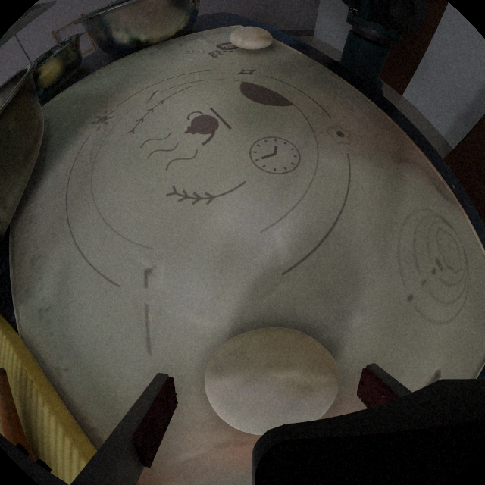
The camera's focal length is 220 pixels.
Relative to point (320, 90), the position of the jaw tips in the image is lower.
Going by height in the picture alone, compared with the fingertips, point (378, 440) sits lower.
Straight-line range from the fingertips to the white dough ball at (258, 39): 36.7 centimeters.
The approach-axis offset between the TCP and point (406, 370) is 2.6 centimeters.
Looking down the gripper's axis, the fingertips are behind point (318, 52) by 15.1 centimeters.
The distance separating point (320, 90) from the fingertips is 27.4 centimeters.
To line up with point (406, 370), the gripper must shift right.
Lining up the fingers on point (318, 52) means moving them 11.0 centimeters right and 37.7 centimeters up.
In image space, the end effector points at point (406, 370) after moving down.
